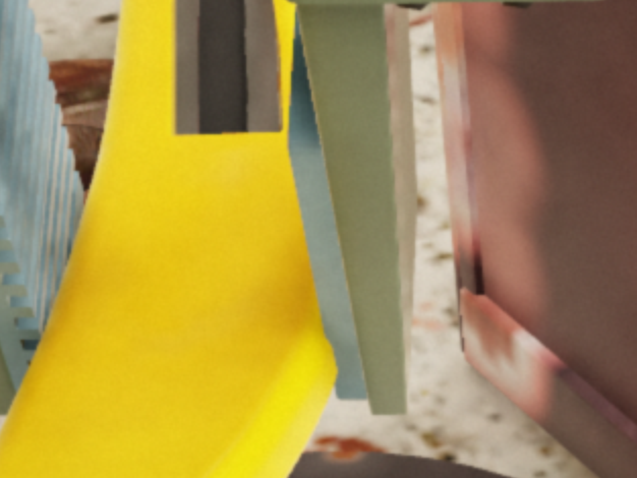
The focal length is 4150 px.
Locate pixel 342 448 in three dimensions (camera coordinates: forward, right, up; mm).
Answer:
(635, 4, -32)

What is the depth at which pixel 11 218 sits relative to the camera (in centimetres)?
36.1

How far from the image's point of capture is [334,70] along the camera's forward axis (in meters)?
0.33

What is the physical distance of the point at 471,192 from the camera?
0.63 metres

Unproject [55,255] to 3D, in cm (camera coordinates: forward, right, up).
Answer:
(38.4, -2.4, -0.1)

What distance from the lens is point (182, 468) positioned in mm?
356

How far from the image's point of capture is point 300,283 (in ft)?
1.24

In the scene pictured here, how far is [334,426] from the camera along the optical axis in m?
0.64

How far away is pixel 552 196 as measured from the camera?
60.7cm

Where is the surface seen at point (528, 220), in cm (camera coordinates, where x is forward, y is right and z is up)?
(61.7, 3.1, 0.3)

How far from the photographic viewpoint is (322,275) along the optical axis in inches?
14.36

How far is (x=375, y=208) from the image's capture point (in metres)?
0.35
